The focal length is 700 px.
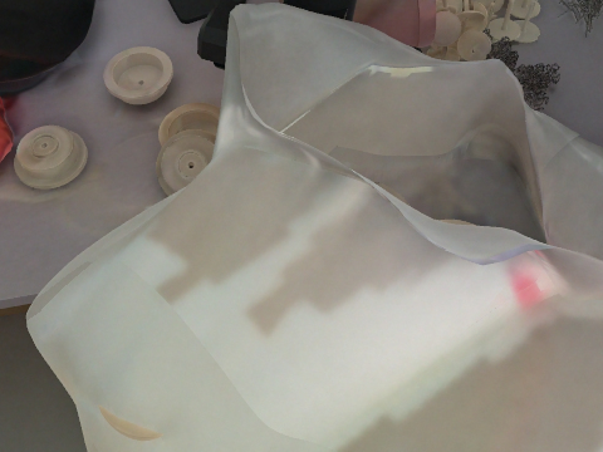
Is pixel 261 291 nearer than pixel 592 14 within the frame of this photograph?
Yes

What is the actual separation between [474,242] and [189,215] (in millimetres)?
162

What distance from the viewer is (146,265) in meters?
0.40

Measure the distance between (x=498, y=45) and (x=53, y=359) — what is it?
53.7 cm

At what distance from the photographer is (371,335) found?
0.36m

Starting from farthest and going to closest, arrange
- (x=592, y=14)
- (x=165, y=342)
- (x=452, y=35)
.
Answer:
(x=592, y=14) → (x=452, y=35) → (x=165, y=342)

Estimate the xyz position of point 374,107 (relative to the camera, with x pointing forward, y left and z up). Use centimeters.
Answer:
(51.5, -5.4, 8.7)

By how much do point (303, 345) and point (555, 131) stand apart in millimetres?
279

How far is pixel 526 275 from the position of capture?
351mm

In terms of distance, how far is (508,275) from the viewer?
0.35m

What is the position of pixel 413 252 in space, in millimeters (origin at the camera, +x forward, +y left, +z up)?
(361, -58, -14)

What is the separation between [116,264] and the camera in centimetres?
40.9

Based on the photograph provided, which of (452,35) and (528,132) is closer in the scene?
(528,132)

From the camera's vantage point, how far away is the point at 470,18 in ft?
2.38

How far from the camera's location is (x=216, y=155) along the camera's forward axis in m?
0.40

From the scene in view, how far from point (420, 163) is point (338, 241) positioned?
240 mm

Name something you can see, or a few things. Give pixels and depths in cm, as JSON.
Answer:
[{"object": "cream flanged cap", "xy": [137, 67], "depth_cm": 74.0}]

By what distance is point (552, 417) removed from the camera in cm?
35.9
